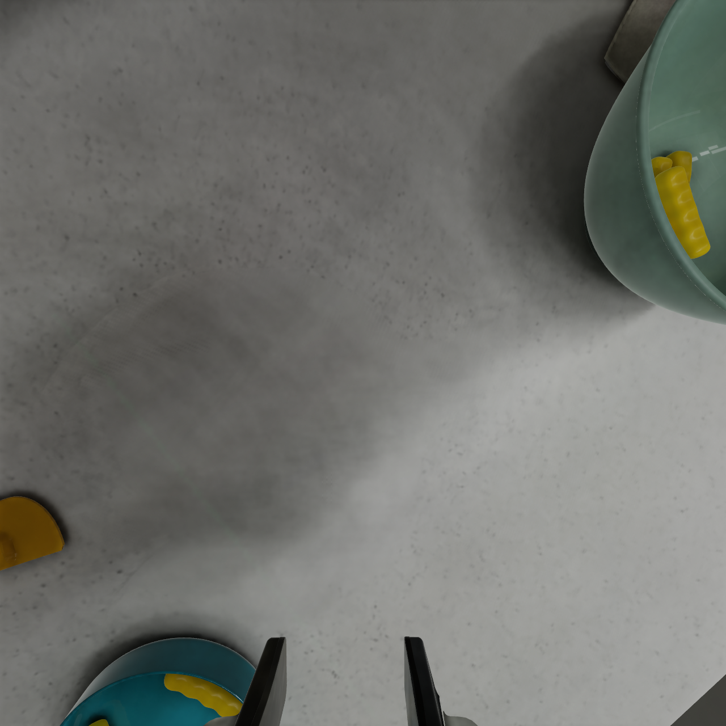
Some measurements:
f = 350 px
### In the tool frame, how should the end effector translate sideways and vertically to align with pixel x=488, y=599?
8.5 centimetres to the right; 4.3 centimetres down

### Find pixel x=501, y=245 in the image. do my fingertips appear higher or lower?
lower

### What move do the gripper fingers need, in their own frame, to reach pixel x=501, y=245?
9.2 centimetres to the right; 18.1 centimetres up; 9.3 centimetres forward

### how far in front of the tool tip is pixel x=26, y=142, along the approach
6.6 centimetres

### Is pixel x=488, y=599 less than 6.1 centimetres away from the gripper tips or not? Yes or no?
no

